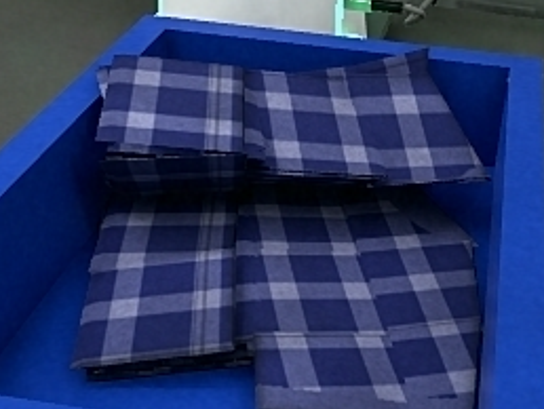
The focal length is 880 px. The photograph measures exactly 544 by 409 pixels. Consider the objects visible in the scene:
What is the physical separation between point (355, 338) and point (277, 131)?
5.15 inches

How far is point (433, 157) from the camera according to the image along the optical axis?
0.512 meters

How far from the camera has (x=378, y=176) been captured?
1.615 ft

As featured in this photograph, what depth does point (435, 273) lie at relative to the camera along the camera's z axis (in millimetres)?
486

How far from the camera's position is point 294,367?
0.413 m

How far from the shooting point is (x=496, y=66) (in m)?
0.555

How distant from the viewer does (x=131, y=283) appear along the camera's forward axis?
1.514 feet

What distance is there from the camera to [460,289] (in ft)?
1.551

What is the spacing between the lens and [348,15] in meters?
0.767

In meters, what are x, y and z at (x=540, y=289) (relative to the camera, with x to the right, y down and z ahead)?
(0.113, 0.036, 0.359)

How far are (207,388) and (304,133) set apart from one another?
0.523 ft

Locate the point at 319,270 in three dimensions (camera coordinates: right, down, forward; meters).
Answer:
(0.027, 0.037, 0.484)

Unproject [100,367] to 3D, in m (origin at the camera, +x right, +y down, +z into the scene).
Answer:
(-0.079, 0.076, 0.423)

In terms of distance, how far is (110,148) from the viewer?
46.0cm

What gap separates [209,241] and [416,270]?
0.116m
